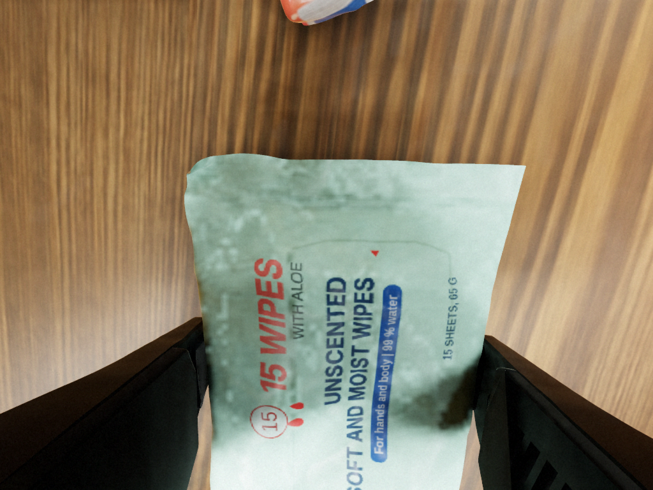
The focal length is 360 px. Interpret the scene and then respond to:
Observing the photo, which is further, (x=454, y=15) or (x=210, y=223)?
(x=454, y=15)

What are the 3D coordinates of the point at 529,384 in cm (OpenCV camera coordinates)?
(3.8, 2.6, 6.8)

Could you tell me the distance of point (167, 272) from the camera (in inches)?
4.62

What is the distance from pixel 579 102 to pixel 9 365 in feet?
0.668

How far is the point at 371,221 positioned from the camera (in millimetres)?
85

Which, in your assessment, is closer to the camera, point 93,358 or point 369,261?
point 369,261

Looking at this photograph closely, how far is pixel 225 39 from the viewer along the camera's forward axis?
0.103 m

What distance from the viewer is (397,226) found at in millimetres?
85

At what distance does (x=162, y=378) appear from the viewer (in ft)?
0.216

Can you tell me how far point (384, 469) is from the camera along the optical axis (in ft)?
0.296

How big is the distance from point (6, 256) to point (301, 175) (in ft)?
0.328

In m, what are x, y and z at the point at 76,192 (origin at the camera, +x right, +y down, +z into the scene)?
(-0.076, -0.016, 0.110)

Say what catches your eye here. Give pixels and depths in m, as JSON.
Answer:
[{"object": "wet wipes packet", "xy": [308, 290], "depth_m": 0.077}]

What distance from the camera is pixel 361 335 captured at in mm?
81

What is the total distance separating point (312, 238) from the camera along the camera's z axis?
0.265 ft

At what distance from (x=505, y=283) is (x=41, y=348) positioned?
158mm

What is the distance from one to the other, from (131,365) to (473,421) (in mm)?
126
